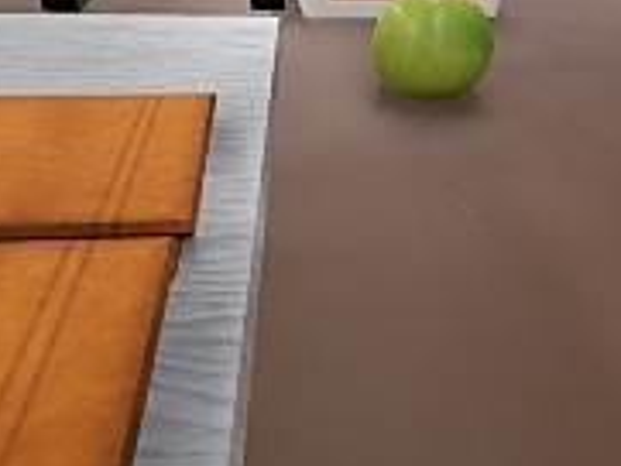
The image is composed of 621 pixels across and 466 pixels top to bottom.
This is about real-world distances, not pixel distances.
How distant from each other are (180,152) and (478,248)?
20.0 centimetres

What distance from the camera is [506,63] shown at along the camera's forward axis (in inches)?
22.91

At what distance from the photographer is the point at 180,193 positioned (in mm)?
153

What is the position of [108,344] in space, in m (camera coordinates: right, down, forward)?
(-0.029, 0.016, 0.113)

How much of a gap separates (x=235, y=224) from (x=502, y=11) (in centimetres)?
65.9

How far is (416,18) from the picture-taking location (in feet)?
1.52

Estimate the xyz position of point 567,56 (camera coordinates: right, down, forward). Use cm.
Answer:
(22.3, -15.3, 60.0)

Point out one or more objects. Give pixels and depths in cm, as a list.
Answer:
- green apple (440, 42): 46.2 cm

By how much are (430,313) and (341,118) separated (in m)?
0.21

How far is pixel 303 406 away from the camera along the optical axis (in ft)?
0.83

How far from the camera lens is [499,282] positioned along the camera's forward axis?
1.028ft

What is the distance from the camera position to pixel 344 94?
1.691 feet

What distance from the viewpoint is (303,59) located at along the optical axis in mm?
585

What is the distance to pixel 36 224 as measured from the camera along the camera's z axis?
14.2 centimetres
